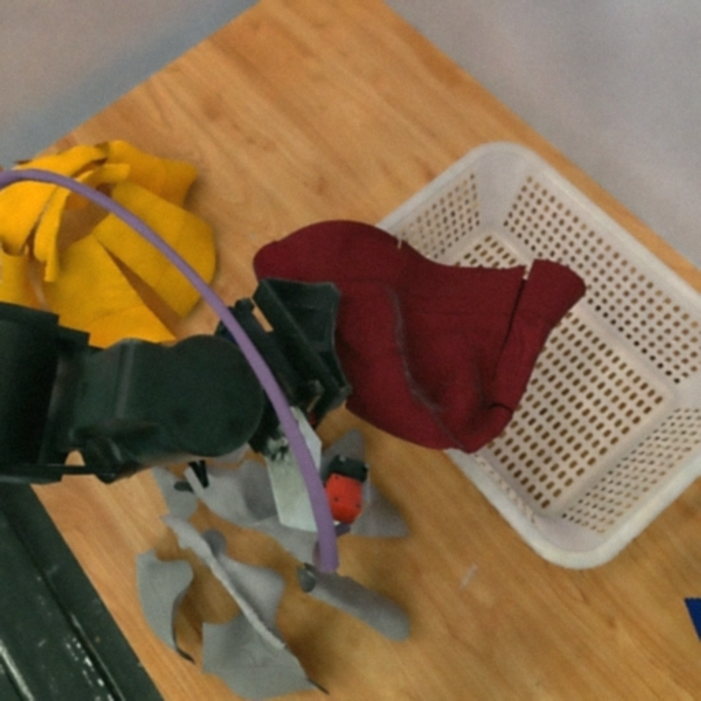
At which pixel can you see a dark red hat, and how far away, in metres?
[460, 338], 0.500 metres

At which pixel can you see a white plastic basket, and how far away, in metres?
(496, 170), 0.630 metres

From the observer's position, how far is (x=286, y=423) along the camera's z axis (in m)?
0.267

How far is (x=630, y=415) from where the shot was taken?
62.5cm

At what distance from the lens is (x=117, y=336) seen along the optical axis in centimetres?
67.7

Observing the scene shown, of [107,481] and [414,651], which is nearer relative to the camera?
[107,481]

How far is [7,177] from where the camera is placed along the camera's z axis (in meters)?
0.290

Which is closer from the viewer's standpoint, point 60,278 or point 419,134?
point 60,278

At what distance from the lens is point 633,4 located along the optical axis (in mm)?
524

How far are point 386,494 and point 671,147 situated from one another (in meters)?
0.442

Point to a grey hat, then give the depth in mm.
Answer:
(258, 637), 502 mm

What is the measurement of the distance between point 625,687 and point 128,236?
0.636 m

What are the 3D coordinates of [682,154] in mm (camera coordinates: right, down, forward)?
(320, -189, 587)

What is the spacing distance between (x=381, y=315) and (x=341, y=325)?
3.7cm

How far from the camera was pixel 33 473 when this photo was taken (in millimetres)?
294

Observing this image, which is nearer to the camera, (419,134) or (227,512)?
(227,512)

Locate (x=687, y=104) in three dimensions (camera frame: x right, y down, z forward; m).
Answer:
(0.302, -0.220, 0.546)

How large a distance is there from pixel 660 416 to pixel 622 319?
0.343 ft

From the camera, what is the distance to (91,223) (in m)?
0.746

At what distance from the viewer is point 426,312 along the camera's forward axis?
52.2cm
